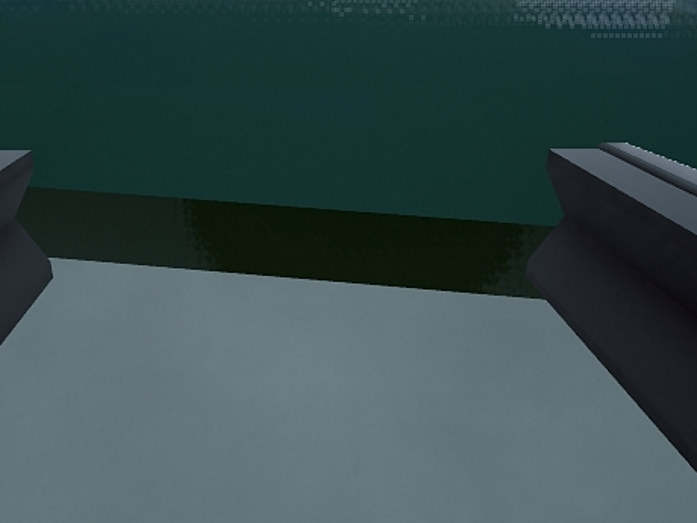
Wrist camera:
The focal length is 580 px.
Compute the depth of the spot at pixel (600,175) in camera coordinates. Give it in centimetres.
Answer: 8.0 cm or so.
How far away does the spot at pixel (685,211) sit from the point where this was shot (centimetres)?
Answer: Its depth is about 6.8 cm.
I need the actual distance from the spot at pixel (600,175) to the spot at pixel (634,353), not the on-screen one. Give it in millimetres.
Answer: Somewhere around 23 mm.
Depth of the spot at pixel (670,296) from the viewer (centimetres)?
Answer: Its depth is about 7.3 cm.
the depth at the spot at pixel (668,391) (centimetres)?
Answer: The depth is 6.7 cm.
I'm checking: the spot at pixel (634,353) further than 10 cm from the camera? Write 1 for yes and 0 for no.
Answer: 0
